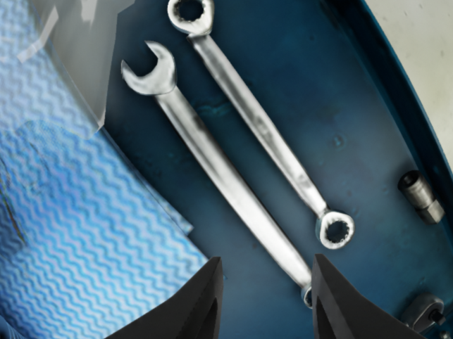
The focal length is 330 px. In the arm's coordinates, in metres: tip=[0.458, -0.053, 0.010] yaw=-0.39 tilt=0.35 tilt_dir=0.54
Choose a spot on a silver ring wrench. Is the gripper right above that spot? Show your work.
Silver ring wrench: at (206, 22)
Spot straight below the gripper: (244, 216)
Gap right in the image ≈ -0.021 m
Gap up in the image ≈ 0.097 m
Image right, in the arm's axes = (cos(yaw), sin(yaw)) = (cos(-0.39), sin(-0.39)) = (0.925, -0.380)
Image up, in the arm's axes = (-sin(yaw), cos(yaw)) = (0.380, 0.925)
Move = gap right × image right + gap up × image up = -0.021 × (0.925, -0.380) + 0.097 × (0.380, 0.925) = (0.017, 0.098) m
New position = tip + move = (0.458, -0.053) + (0.017, 0.098) = (0.475, 0.045) m
Length of the move = √(0.017² + 0.098²) = 0.099 m
Lined up (within 0.02 m)? 0.099 ≥ 0.02, so no
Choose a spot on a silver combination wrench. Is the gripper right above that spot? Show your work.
Silver combination wrench: at (188, 133)
Spot straight below the gripper: (244, 216)
Gap right in the image ≈ -0.027 m
Gap up in the image ≈ 0.043 m
Image right, in the arm's axes = (cos(yaw), sin(yaw)) = (cos(-0.39), sin(-0.39)) = (0.925, -0.380)
Image up, in the arm's axes = (-sin(yaw), cos(yaw)) = (0.380, 0.925)
Move = gap right × image right + gap up × image up = -0.027 × (0.925, -0.380) + 0.043 × (0.380, 0.925) = (-0.009, 0.050) m
New position = tip + move = (0.458, -0.053) + (-0.009, 0.050) = (0.449, -0.003) m
Length of the move = √((-0.009)² + 0.050²) = 0.051 m
Lined up (within 0.02 m)? 0.051 ≥ 0.02, so no
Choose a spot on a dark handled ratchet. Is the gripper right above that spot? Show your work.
Dark handled ratchet: at (426, 315)
Spot straight below the gripper: (244, 216)
Gap right in the image ≈ 0.125 m
Gap up in the image ≈ -0.085 m
Image right, in the arm's axes = (cos(yaw), sin(yaw)) = (cos(-0.39), sin(-0.39)) = (0.925, -0.380)
Image up, in the arm's axes = (-sin(yaw), cos(yaw)) = (0.380, 0.925)
Move = gap right × image right + gap up × image up = 0.125 × (0.925, -0.380) + (-0.085) × (0.380, 0.925) = (0.083, -0.126) m
New position = tip + move = (0.458, -0.053) + (0.083, -0.126) = (0.541, -0.179) m
Length of the move = √(0.083² + (-0.126)²) = 0.151 m
Lined up (within 0.02 m)? 0.151 ≥ 0.02, so no
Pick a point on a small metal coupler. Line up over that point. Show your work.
Small metal coupler: at (433, 215)
Spot straight below the gripper: (244, 216)
Gap right in the image ≈ 0.114 m
Gap up in the image ≈ -0.007 m
Image right, in the arm's axes = (cos(yaw), sin(yaw)) = (cos(-0.39), sin(-0.39)) = (0.925, -0.380)
Image up, in the arm's axes = (-sin(yaw), cos(yaw)) = (0.380, 0.925)
Move = gap right × image right + gap up × image up = 0.114 × (0.925, -0.380) + (-0.007) × (0.380, 0.925) = (0.103, -0.050) m
New position = tip + move = (0.458, -0.053) + (0.103, -0.050) = (0.561, -0.103) m
Length of the move = √(0.103² + (-0.050)²) = 0.114 m
Lined up to begin with (within 0.02 m)? 0.114 ≥ 0.02, so no
